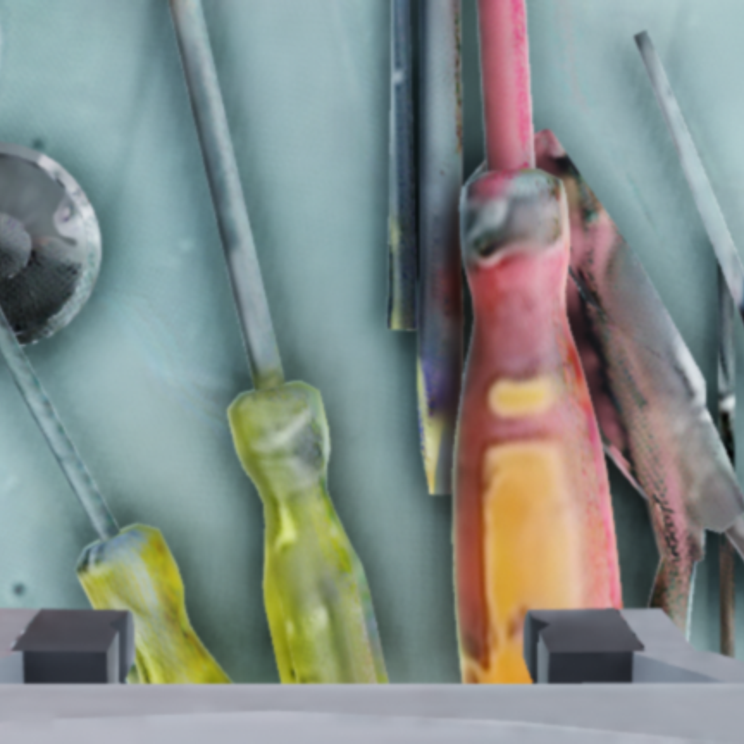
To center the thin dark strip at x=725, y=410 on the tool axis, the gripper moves 76 mm to the right and 12 mm up.
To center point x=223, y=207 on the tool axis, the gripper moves 20 mm to the left and 51 mm up.
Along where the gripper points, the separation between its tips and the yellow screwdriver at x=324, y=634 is 86 mm.
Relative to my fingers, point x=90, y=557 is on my left.
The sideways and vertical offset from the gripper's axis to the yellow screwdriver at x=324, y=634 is 1 mm to the left and 24 mm down.
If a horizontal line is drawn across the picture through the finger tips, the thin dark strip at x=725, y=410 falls above it.
